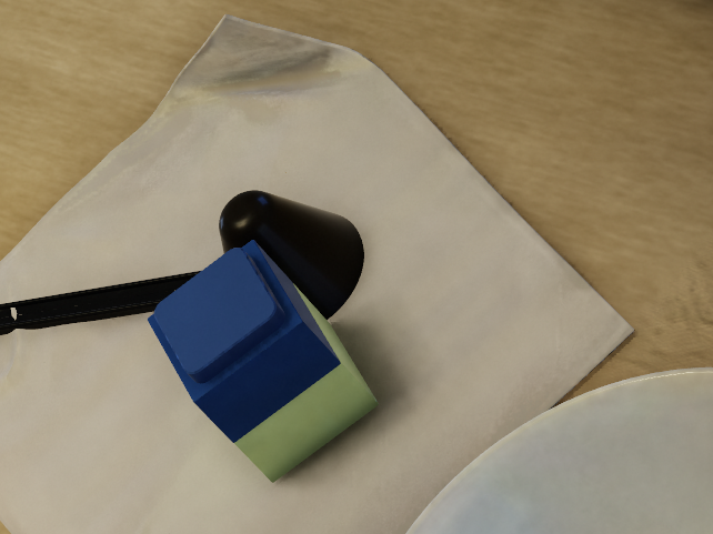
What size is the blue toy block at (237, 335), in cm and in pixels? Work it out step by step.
True size ≈ 3.7 cm
Edge pixels: (194, 276), (287, 402)
Apparent size = √((287 - 194)² + (402 - 276)²) = 157 px
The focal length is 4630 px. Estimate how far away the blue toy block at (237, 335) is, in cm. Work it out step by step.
Distance from the camera = focal length · true size / apparent size = 4630 · 3.7 / 157 = 109.1 cm
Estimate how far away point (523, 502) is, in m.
1.016
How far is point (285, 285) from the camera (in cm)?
109.2
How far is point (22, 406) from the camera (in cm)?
116.3
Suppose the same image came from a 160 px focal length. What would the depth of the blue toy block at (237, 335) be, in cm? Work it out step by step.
Distance from the camera = focal length · true size / apparent size = 160 · 3.7 / 157 = 3.8 cm
